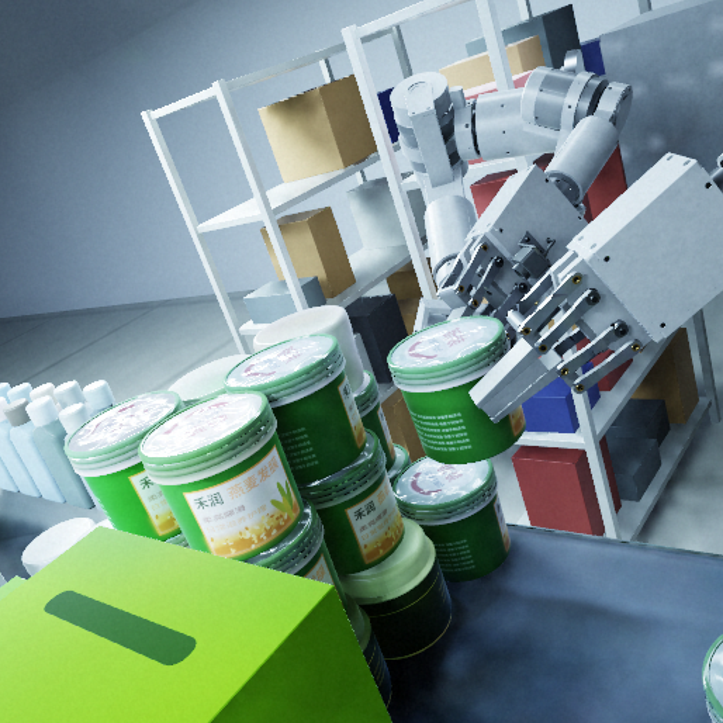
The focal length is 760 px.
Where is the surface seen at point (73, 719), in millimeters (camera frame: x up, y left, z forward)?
(-139, 112, 290)

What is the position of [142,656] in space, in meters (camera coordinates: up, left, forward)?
(-0.123, 0.091, 0.313)

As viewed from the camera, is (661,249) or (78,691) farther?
(661,249)

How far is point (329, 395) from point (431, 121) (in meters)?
0.62

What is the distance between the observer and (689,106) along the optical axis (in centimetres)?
93.6

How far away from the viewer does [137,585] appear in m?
0.36

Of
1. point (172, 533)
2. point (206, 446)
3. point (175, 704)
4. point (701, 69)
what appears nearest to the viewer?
point (175, 704)

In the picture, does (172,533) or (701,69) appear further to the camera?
(701,69)

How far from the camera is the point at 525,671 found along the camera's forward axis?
0.60m

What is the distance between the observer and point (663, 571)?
655 millimetres

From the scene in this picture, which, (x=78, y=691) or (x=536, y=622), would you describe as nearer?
(x=78, y=691)

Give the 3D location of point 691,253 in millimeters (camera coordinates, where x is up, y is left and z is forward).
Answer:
(74, -227, 538)

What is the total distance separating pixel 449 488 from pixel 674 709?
0.818ft

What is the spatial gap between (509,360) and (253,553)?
0.23 metres

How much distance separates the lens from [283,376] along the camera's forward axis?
1.868ft

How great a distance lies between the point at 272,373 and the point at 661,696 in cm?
36.5

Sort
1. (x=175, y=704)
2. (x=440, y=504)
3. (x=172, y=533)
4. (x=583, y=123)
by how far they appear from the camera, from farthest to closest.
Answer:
(x=583, y=123) > (x=440, y=504) > (x=172, y=533) > (x=175, y=704)

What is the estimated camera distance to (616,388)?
2466 millimetres

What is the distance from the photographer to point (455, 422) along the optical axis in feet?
1.99

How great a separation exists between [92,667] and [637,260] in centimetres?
42.3

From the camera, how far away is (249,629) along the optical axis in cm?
30.8

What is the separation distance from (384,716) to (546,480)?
86.25 inches

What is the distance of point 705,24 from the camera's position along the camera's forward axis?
2.909 ft
